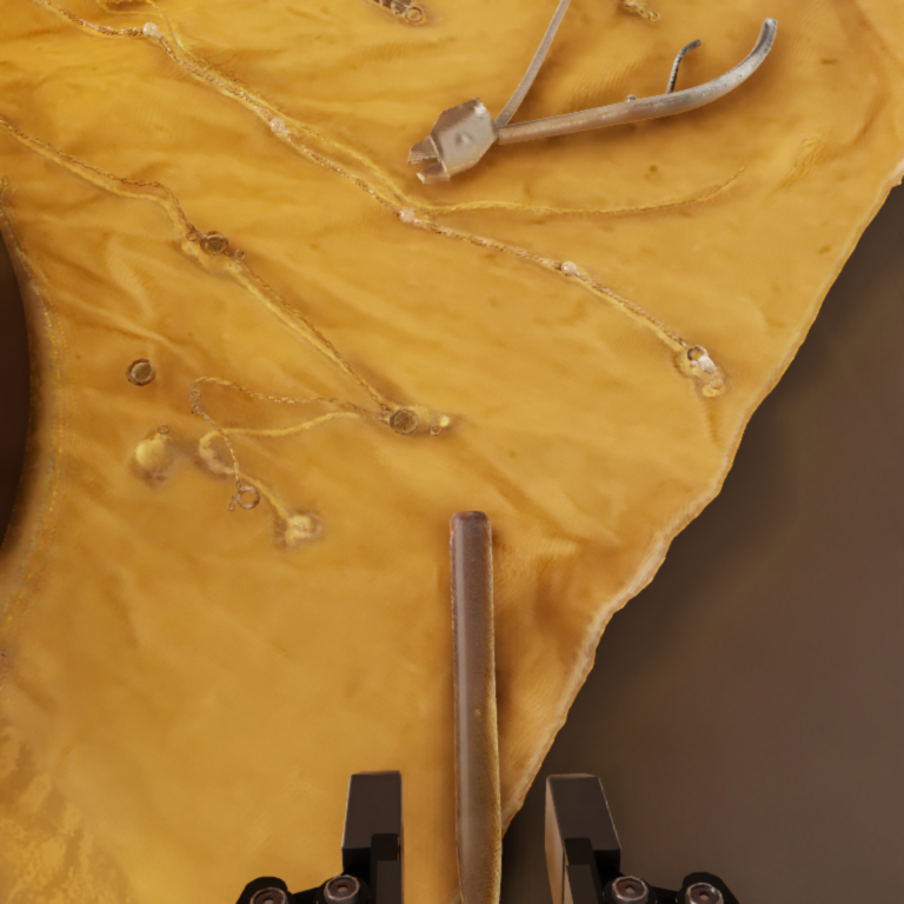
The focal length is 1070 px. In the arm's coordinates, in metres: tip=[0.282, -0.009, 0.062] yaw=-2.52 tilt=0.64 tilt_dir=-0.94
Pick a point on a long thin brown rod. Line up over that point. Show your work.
Long thin brown rod: at (479, 732)
Where the gripper would land: (464, 800)
Error right in the picture ≈ 0.003 m
Error up in the picture ≈ 0.013 m
Picture right, in the arm's axes = (cos(yaw), sin(yaw)) = (cos(-2.52), sin(-2.52)) = (-0.813, -0.582)
Picture up, in the arm's axes = (-sin(yaw), cos(yaw)) = (0.582, -0.813)
Move = error right × picture right + error up × picture up = 0.003 × (-0.813, -0.582) + 0.013 × (0.582, -0.813) = (0.005, -0.012) m
Goal = tip + move = (0.282, -0.009) + (0.005, -0.012) = (0.287, -0.021) m
Length of the move = √(0.005² + (-0.012)²) = 0.013 m
Lined up already (within 0.02 m)? 0.013 < 0.02, so yes
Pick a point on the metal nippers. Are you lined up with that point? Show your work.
Metal nippers: at (459, 125)
Where the gripper would land: (464, 800)
Error right in the picture ≈ 0.000 m
Error up in the picture ≈ 0.148 m
Picture right, in the arm's axes = (cos(yaw), sin(yaw)) = (cos(-2.52), sin(-2.52)) = (-0.813, -0.582)
Picture up, in the arm's axes = (-sin(yaw), cos(yaw)) = (0.582, -0.813)
Move = error right × picture right + error up × picture up = 0.000 × (-0.813, -0.582) + 0.148 × (0.582, -0.813) = (0.086, -0.120) m
Goal = tip + move = (0.282, -0.009) + (0.086, -0.120) = (0.368, -0.129) m
Length of the move = √(0.086² + (-0.120)²) = 0.148 m
Lined up (within 0.02 m)? 0.148 ≥ 0.02, so no
